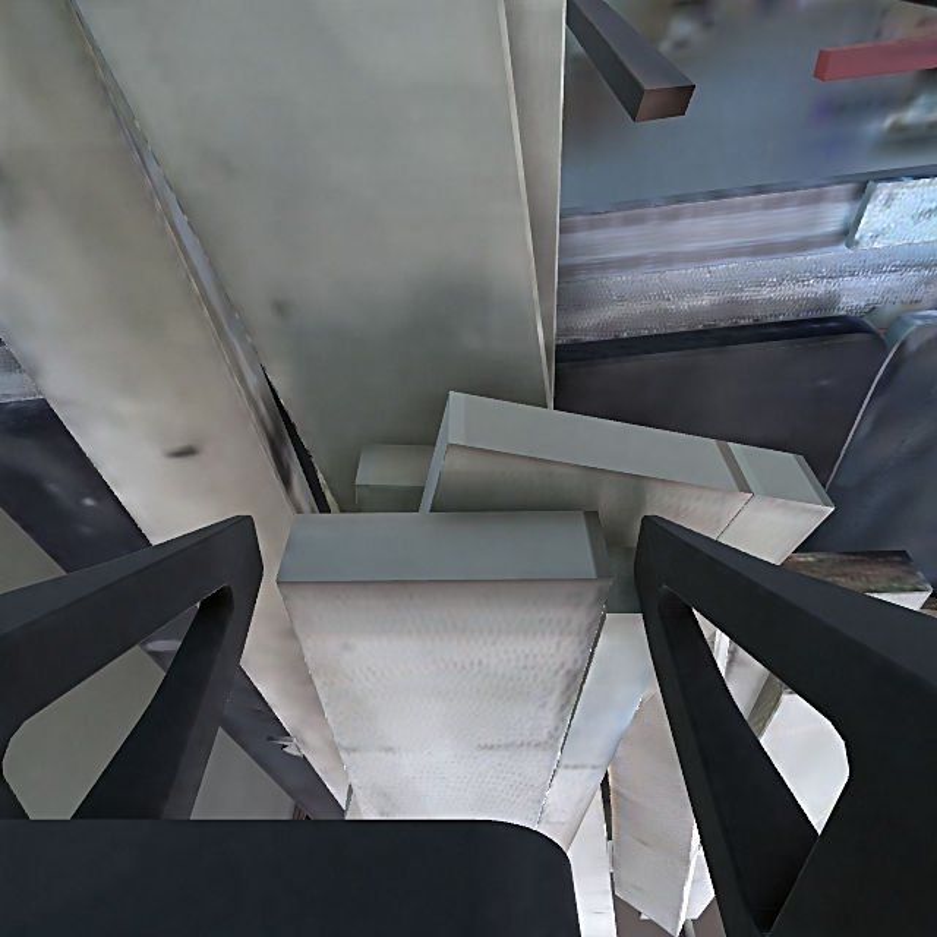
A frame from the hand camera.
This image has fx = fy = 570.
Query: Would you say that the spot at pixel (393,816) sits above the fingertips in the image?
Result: No.
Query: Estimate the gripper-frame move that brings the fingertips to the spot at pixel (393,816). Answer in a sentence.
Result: You'd move 2.2cm to the left, 13.2cm down and 2.3cm forward.
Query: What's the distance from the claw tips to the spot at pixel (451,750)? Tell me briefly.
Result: 7.7cm away.
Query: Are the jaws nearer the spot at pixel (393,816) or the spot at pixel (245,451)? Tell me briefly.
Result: Nearer: the spot at pixel (245,451)
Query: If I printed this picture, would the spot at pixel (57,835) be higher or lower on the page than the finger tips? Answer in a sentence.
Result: The spot at pixel (57,835) is lower in the picture.
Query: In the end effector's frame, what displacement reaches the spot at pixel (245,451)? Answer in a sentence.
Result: In gripper coordinates, the offset from the fingertips to the spot at pixel (245,451) is 6.9cm to the left, 1.7cm down and 7.3cm forward.
